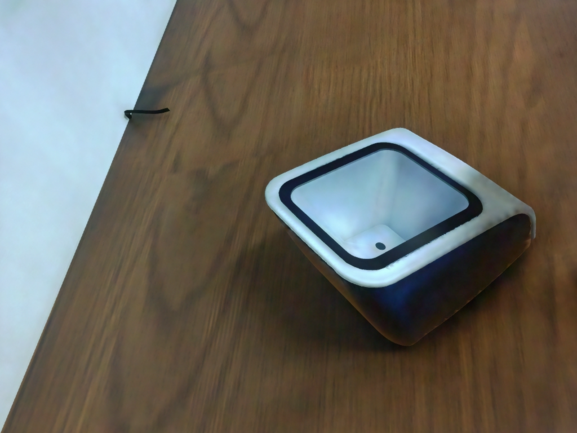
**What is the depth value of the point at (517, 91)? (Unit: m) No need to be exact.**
0.36

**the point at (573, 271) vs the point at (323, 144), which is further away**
point at (323, 144)

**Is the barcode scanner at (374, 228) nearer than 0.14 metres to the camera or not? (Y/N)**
N

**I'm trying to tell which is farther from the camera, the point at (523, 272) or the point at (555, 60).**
point at (555, 60)

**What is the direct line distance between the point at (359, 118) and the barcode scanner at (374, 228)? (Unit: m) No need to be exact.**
0.14

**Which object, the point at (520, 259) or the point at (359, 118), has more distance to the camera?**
point at (359, 118)

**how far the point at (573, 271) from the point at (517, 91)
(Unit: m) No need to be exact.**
0.15

